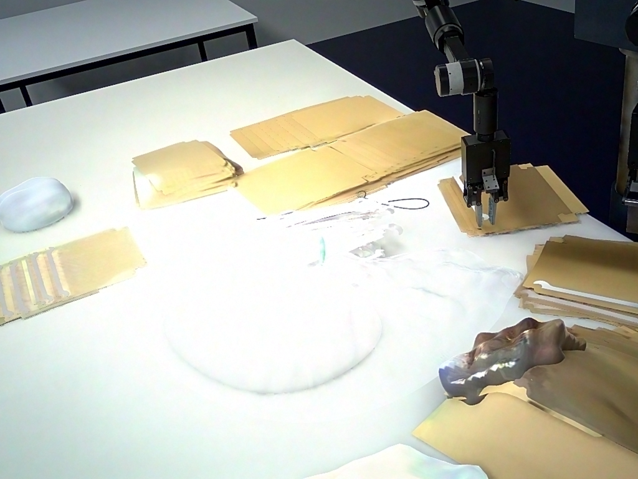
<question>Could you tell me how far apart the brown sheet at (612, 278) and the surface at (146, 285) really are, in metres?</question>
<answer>1.00 metres</answer>
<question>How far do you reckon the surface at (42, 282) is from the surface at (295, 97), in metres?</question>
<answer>1.22 metres</answer>
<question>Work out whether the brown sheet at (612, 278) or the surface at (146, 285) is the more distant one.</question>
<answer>The surface at (146, 285)</answer>
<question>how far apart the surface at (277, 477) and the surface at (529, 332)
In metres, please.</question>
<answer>0.44 metres</answer>
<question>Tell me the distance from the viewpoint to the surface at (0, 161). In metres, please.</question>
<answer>2.43 metres</answer>
